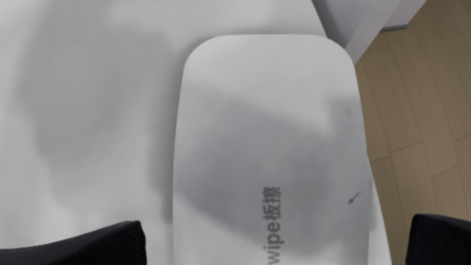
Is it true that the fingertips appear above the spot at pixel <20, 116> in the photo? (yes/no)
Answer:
no
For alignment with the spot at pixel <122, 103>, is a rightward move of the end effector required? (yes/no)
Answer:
no
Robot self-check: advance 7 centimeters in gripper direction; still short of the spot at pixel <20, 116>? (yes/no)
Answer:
no
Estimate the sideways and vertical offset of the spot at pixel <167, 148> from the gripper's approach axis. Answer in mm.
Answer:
left by 47 millimeters, up by 29 millimeters
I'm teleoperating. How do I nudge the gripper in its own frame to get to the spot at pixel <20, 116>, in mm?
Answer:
left by 155 millimeters, up by 41 millimeters, forward by 36 millimeters
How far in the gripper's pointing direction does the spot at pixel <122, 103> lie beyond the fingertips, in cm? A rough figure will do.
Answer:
approximately 4 centimeters
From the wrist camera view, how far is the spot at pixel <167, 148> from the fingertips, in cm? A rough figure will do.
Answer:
approximately 6 centimeters
